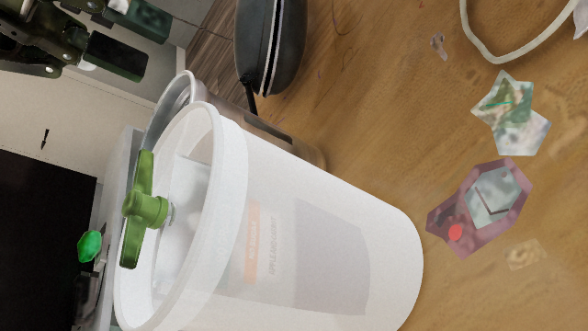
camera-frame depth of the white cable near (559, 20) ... 242 mm
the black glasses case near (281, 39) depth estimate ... 454 mm
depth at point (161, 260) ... 242 mm
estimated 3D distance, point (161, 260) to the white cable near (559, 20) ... 223 mm
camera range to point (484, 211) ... 259 mm
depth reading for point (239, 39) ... 454 mm
